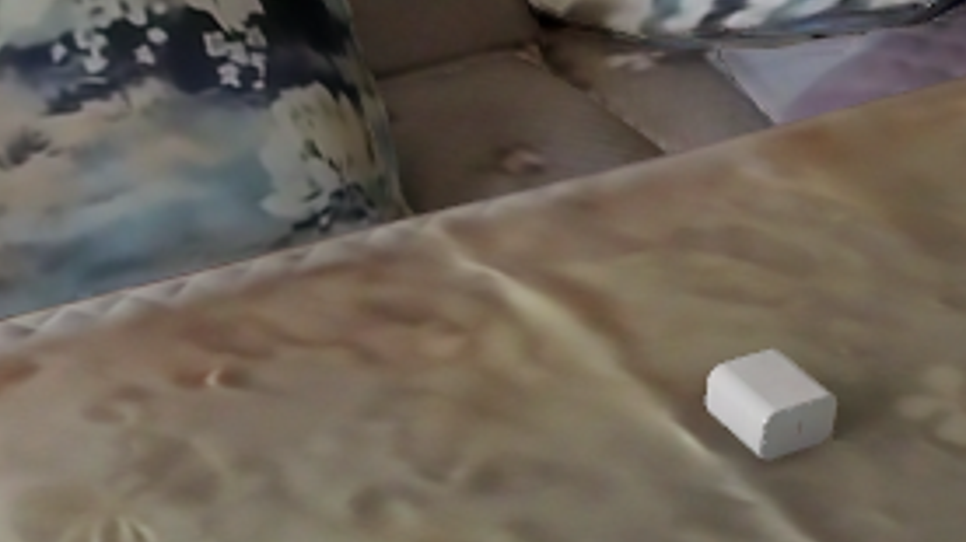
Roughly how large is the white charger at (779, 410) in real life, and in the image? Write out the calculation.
Physical size ~ 5.6 cm
Opposite edges: (722, 363), (818, 443)
Size in the image = sqrt((818 - 722)**2 + (443 - 363)**2) = 125 px
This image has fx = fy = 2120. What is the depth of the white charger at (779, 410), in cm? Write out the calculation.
Distance from the camera = focal length * physical size / size in the image = 2120 * 5.6 / 125 = 95.0 cm
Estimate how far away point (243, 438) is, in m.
0.972
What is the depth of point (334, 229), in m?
1.663
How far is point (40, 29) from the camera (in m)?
1.576
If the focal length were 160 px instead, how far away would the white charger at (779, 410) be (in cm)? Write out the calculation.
Distance from the camera = focal length * physical size / size in the image = 160 * 5.6 / 125 = 7.2 cm
